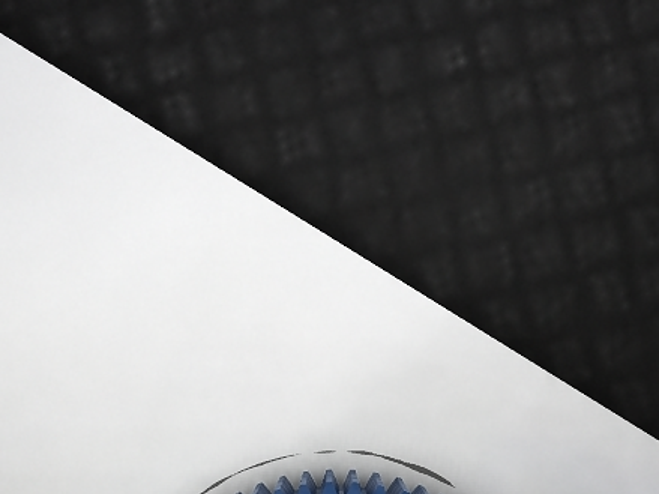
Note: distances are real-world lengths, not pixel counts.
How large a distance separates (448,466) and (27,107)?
76mm

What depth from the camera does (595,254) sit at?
10.6 cm

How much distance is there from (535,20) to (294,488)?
7.9 cm

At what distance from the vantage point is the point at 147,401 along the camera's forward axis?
96mm

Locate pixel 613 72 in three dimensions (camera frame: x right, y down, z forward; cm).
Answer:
(4.4, -2.7, 11.1)

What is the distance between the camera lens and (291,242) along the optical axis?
0.099 m

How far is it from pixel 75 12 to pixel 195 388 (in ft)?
0.199

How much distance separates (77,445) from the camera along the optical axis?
0.095 meters

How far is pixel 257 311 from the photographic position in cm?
9.8

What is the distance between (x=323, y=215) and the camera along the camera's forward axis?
0.107 m

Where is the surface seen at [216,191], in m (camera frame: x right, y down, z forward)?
(-0.016, -0.008, 0.100)

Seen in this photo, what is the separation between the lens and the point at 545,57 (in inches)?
4.37

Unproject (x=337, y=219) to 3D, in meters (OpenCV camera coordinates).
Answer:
(0.001, -0.004, 0.107)

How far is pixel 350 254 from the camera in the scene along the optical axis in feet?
0.324

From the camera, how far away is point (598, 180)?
0.108 meters

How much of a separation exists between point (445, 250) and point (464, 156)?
1.5 cm

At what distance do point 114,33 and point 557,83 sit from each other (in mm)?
68
